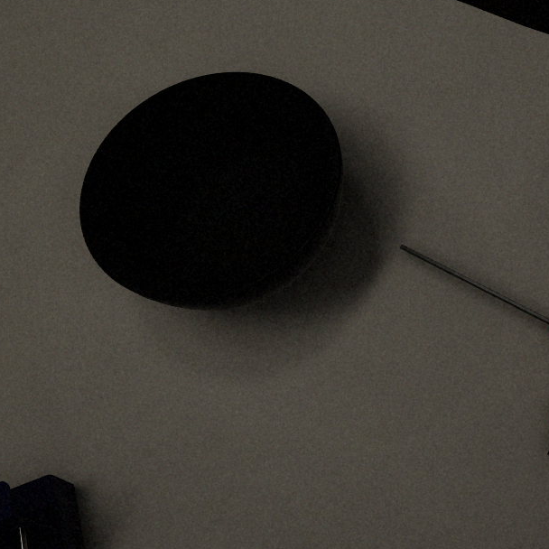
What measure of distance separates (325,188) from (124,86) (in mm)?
213

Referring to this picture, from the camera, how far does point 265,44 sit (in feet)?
2.315

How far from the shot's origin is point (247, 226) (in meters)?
0.651

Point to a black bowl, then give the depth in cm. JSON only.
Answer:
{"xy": [164, 208], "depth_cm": 66.8}

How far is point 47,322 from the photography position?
679mm

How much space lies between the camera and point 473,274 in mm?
593

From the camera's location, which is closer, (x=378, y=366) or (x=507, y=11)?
(x=378, y=366)

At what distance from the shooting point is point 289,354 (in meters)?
0.610

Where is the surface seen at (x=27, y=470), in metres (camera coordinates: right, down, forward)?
(-0.161, 0.128, 0.635)

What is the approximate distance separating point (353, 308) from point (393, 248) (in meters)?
0.047

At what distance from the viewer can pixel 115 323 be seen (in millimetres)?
661

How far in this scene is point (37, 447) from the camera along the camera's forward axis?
64.0 cm

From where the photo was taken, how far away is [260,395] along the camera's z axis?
0.605 metres

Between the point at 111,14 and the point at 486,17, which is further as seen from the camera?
the point at 111,14

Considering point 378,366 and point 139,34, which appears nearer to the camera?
point 378,366

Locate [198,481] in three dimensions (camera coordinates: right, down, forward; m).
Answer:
(-0.047, 0.127, 0.595)

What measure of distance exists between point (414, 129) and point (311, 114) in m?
0.074
